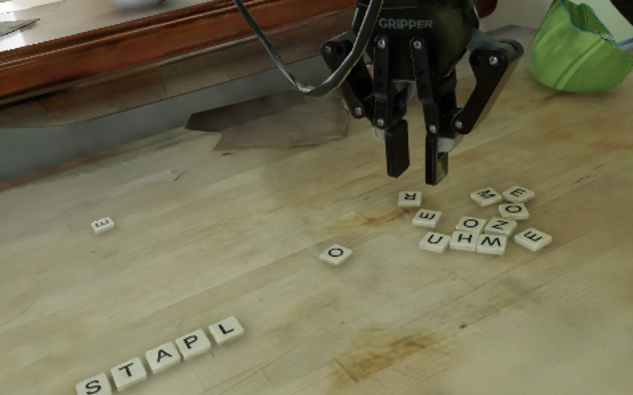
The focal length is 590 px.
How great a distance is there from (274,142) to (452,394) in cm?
39.0

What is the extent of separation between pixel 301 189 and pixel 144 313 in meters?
0.20

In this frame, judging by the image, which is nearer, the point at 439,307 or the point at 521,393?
the point at 521,393

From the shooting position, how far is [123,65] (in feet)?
1.83

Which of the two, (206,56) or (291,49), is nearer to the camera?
(206,56)

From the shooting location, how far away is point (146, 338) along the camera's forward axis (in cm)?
38.7

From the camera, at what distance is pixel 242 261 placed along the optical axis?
0.46 meters

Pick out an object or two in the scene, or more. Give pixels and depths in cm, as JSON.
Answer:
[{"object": "green pouch", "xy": [591, 48], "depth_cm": 64.1}, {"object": "brown paper", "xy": [283, 111], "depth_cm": 73.5}]

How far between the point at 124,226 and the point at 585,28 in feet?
2.06

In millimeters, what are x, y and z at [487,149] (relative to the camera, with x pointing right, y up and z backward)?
(163, 46, -573)

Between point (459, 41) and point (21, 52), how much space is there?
15.17 inches

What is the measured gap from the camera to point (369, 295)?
0.40 metres

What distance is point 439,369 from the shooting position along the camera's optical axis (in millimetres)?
334

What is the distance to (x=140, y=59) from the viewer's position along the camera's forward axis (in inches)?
22.15

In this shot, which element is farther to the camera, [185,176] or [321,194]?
[185,176]

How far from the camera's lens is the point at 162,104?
860mm

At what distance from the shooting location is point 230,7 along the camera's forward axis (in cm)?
59.8

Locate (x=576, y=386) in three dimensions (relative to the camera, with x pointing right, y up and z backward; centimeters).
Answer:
(13.7, -10.0, -31.3)
